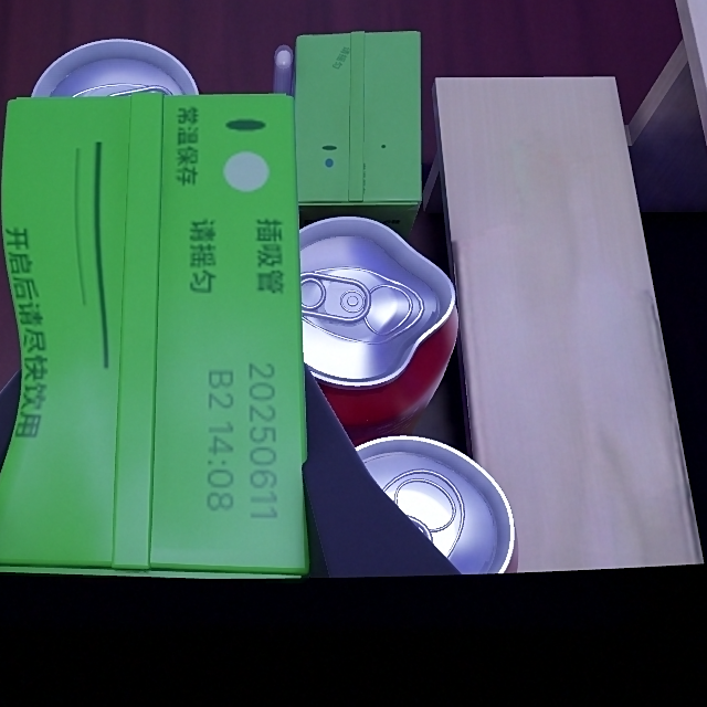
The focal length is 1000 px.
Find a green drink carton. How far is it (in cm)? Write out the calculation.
Pixel: (209, 227)
Opposite edges: (19, 335), (302, 335)
Size in the image = 302 - 19 = 283 px
True size ~ 3.4 cm
Distance from the camera = focal length * true size / size in the image = 1000 * 3.4 / 283 = 12.0 cm
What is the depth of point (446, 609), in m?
0.022
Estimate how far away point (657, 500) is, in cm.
32.2
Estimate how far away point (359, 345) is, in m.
0.285
